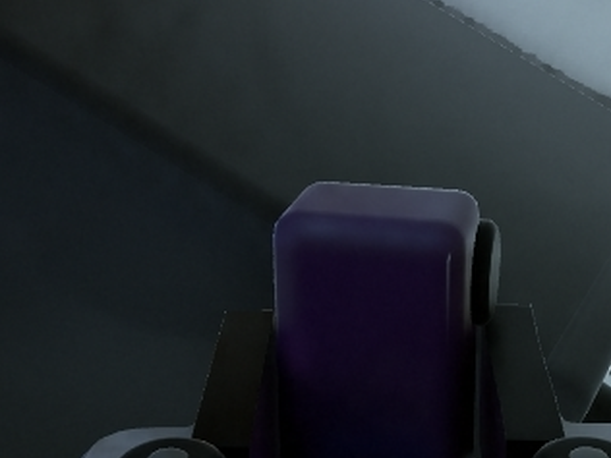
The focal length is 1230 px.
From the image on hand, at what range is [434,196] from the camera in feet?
0.513

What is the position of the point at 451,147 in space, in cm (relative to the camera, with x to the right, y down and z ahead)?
(3.3, -1.8, 27.5)

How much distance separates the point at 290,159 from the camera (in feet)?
0.761

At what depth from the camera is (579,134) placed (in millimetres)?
326

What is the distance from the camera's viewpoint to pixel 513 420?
0.450ft

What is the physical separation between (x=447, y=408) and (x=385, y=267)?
20 millimetres

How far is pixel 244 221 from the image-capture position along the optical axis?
0.212 m

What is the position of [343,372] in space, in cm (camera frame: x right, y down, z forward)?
(0.5, 1.8, 15.4)

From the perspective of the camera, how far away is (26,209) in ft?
0.726

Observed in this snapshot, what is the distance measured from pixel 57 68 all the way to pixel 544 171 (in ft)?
0.404

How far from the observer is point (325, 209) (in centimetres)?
15.2

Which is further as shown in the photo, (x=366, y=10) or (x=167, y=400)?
(x=366, y=10)

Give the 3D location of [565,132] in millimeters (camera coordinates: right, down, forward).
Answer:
(69, -26, 322)

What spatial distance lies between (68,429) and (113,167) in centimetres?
5.4

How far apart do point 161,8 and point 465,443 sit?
0.455 feet

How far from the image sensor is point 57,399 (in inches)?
9.19

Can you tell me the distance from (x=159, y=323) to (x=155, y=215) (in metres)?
0.020

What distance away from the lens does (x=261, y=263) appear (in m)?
0.211

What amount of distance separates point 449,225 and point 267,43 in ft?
0.454
